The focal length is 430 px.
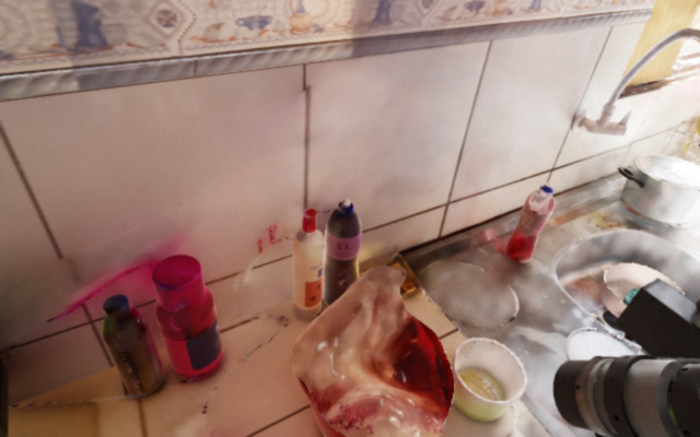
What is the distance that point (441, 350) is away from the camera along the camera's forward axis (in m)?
0.713

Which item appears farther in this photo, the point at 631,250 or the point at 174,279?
the point at 631,250

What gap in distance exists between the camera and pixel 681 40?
3.900ft

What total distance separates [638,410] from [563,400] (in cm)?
7.7

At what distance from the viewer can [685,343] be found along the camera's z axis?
57.1cm

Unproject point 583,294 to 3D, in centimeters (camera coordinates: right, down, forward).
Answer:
(63.8, 20.8, 118.7)

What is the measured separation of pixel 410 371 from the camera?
2.331ft

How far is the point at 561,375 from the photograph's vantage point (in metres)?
0.433

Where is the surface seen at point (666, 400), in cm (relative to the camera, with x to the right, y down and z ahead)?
(25.0, 14.4, 34.3)

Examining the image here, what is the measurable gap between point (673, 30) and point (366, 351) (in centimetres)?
117.1

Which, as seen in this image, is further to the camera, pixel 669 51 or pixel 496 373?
pixel 669 51

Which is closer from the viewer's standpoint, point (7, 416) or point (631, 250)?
point (7, 416)

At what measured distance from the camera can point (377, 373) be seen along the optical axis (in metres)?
0.688

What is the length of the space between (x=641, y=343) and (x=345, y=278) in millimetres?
483

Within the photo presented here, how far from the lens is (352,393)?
60.8cm

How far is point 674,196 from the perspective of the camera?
1.157 metres

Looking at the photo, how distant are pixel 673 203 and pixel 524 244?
491 mm
